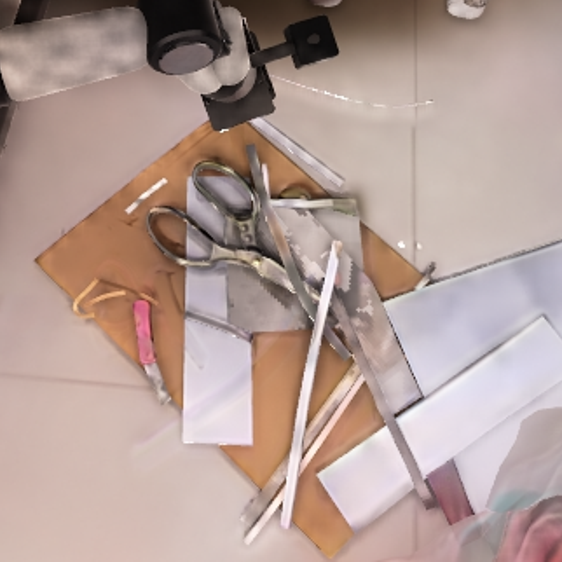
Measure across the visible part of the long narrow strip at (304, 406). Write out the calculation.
Real size ≈ 29.5 cm
Edges: (283, 528), (335, 241)
Apparent size = √((335 - 283)² + (528 - 241)²) = 292 px
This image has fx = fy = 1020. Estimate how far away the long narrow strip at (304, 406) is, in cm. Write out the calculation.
Distance = focal length × real size / apparent size = 1020 × 29.5 / 292 = 103.0 cm
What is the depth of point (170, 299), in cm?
107.5
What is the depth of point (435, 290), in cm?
108.4
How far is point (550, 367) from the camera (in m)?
1.054
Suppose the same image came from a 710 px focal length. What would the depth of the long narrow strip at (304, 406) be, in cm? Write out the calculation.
Distance = focal length × real size / apparent size = 710 × 29.5 / 292 = 71.7 cm
